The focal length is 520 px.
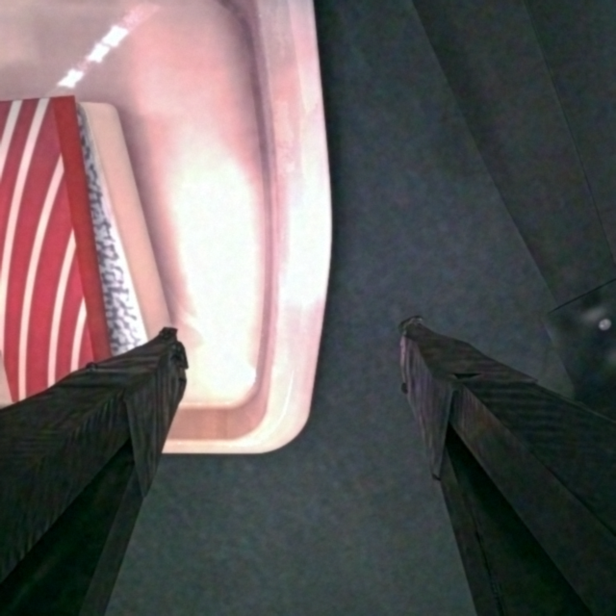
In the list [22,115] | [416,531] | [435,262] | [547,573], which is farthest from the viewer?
[416,531]

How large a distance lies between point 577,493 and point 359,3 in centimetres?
13.3

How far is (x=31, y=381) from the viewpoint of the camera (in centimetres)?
13.7

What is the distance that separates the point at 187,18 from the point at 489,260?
0.111 metres

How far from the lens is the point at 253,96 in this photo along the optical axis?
0.144m

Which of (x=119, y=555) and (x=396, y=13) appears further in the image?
(x=396, y=13)

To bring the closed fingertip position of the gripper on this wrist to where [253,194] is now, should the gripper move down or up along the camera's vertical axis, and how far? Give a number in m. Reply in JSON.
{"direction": "up", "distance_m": 0.041}

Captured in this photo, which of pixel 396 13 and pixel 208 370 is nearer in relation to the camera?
pixel 396 13

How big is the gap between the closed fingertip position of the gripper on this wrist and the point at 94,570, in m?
0.054

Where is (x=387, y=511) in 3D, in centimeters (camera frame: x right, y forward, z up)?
(3.0, 19.7, -7.8)

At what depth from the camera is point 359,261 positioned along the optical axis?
16.3cm

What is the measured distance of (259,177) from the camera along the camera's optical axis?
0.152 m

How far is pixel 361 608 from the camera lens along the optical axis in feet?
0.705

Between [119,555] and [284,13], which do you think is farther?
[284,13]

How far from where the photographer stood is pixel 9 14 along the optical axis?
0.455 ft

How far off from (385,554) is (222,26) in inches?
7.58

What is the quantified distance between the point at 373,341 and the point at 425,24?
3.70 inches

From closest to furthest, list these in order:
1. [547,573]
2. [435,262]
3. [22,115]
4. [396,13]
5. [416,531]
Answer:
[547,573] → [22,115] → [396,13] → [435,262] → [416,531]

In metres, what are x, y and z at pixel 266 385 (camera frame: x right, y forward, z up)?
(-0.014, 0.168, -0.025)

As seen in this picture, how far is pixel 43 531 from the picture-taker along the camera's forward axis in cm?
6.1

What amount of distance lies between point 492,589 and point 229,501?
0.141 metres

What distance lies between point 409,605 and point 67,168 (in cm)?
20.6

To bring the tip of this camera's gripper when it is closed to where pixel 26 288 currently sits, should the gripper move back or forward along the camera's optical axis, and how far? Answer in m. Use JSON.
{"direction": "forward", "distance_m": 0.018}

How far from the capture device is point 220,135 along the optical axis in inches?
5.83

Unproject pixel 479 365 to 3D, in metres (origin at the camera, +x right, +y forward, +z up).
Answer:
(0.029, 0.086, -0.010)

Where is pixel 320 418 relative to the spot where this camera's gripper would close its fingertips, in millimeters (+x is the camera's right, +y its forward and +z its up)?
(7, 73, -32)

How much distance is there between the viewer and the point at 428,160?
0.151m
